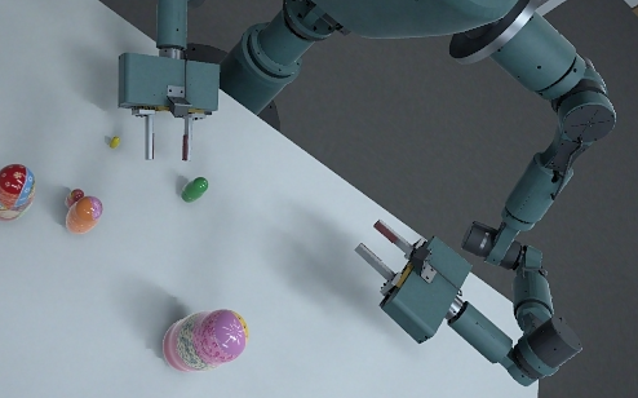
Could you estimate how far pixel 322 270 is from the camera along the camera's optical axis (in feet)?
3.255

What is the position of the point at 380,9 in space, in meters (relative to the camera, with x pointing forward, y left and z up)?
(0.813, -0.094, 0.294)

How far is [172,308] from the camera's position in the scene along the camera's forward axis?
809 mm

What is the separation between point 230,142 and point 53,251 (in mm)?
360

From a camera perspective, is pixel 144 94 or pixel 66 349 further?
pixel 144 94

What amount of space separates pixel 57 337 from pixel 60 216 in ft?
0.555

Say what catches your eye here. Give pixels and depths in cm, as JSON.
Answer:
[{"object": "orange doll", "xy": [80, 217], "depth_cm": 69.4}, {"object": "large pink doll", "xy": [218, 346], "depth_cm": 66.3}]

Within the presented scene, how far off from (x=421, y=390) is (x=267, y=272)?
1.236 feet

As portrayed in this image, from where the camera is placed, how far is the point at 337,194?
1073mm

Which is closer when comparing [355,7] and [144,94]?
[144,94]

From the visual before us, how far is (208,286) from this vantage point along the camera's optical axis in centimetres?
85.4

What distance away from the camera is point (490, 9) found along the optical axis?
707 mm

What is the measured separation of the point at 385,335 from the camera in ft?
3.376

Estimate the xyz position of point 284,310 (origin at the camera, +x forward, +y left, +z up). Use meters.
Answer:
(0.921, 0.061, -0.189)

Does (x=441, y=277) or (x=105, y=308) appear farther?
(x=441, y=277)

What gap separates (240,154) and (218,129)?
0.060m

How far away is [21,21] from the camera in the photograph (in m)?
0.803

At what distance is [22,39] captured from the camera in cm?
79.6
